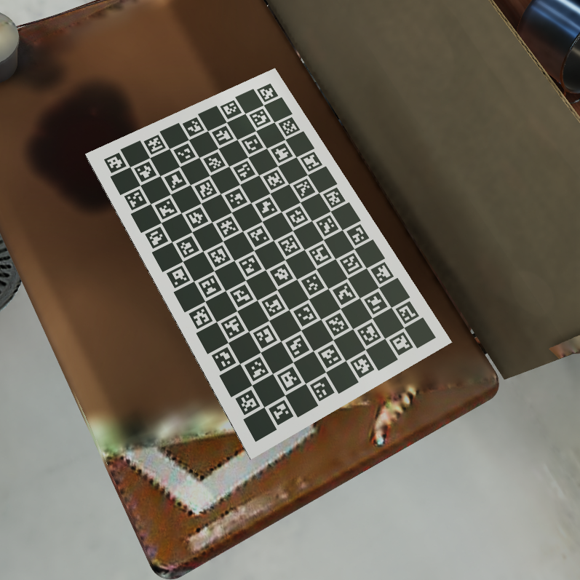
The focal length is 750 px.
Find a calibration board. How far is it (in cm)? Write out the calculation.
Pixel: (180, 184)
Opposite edges: (181, 110), (350, 400)
Span in the image = sqrt((350 - 181)**2 + (400 - 110)**2) = 336 px
Physical span ~ 29.8 cm
Distance = focal length * physical span / span in the image = 750 * 29.8 / 336 = 66.5 cm
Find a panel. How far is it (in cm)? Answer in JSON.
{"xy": [402, 89], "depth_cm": 74.1}
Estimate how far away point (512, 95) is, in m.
0.60
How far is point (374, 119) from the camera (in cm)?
81.6
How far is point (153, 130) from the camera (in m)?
0.69
